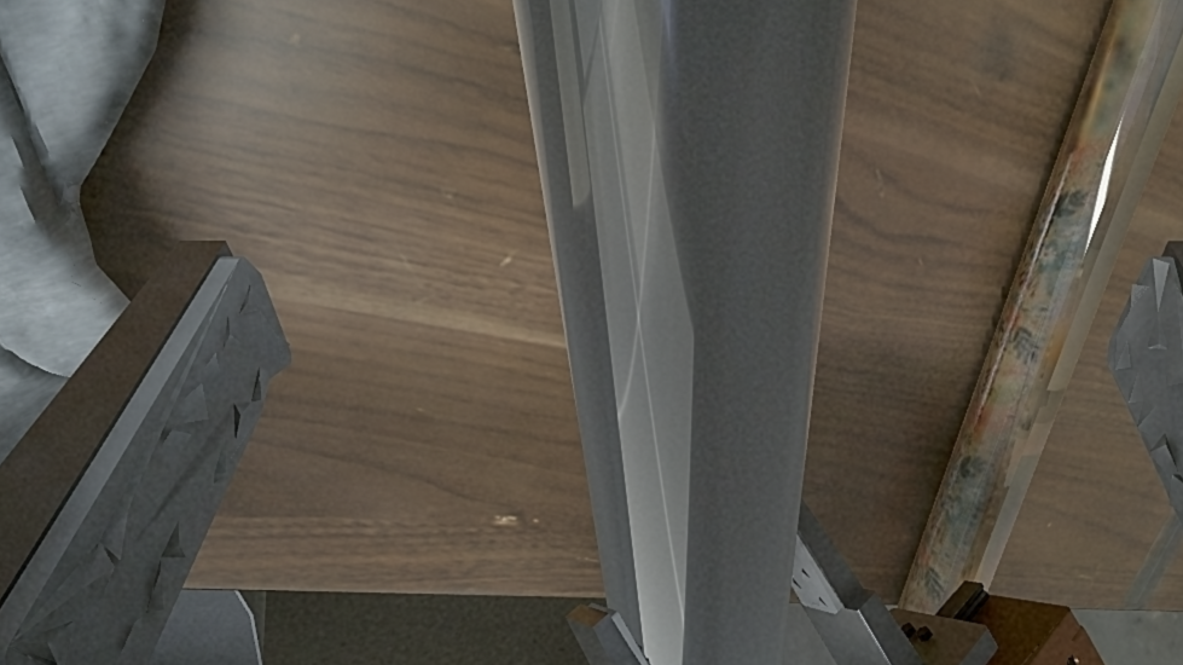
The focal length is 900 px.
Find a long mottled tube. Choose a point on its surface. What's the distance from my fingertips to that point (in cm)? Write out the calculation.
Where the fingertips would meet: at (698, 307), depth ~ 9.0 cm
Long mottled tube: at (1146, 42), depth ~ 34.3 cm
Ahead = object depth - fingertip depth = 34.3 - 9.0 = 25.3 cm
Right of the fingertips ~ 16.4 cm
Down from the fingertips ~ -8.6 cm
Distance = sqrt(ahead**2 + right**2 + down**2) = sqrt(25.3**2 + 16.4**2 + (-8.6)**2) = 31.4 cm
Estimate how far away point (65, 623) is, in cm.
6.2
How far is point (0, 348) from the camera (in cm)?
21.7
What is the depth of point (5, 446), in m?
0.228
